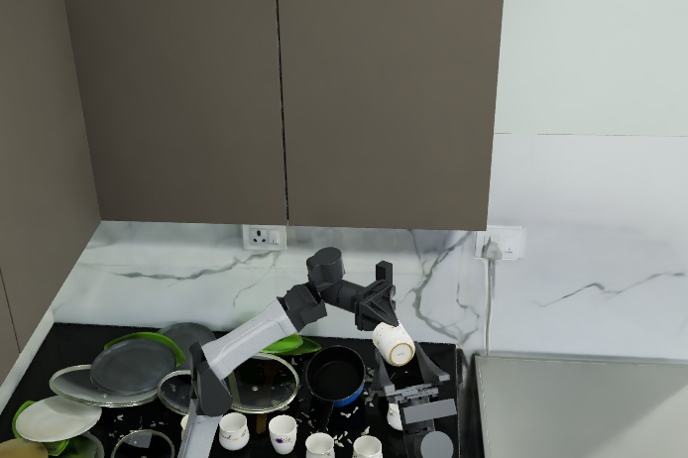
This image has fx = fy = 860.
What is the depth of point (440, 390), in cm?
224.4
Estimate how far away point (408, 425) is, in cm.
151.6
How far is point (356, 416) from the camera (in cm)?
216.7
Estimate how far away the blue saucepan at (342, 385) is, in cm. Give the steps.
True span ≈ 13.5 cm
Edges: (312, 393), (364, 380)
Span in the image = sqrt((364 - 312)^2 + (393 - 380)^2) = 54 px
Distance from the camera = focal length * true span / span in the image = 860 * 13.5 / 54 = 215.0 cm
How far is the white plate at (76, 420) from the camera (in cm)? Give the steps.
True span ≈ 20.5 cm
Edges: (16, 418), (99, 418)
Span in the image = 99 - 16 = 83 px
Distance from the camera = focal length * true span / span in the image = 860 * 20.5 / 83 = 212.4 cm
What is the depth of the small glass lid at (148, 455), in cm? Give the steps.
True span ≈ 14.7 cm
Edges: (111, 455), (174, 455)
Span in the image = 174 - 111 = 63 px
Distance from the camera = focal length * true span / span in the image = 860 * 14.7 / 63 = 200.7 cm
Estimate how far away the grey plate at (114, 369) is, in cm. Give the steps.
True span ≈ 22.6 cm
Edges: (90, 375), (176, 358)
Span in the image = sqrt((176 - 90)^2 + (375 - 358)^2) = 88 px
Distance from the camera = focal length * true span / span in the image = 860 * 22.6 / 88 = 220.9 cm
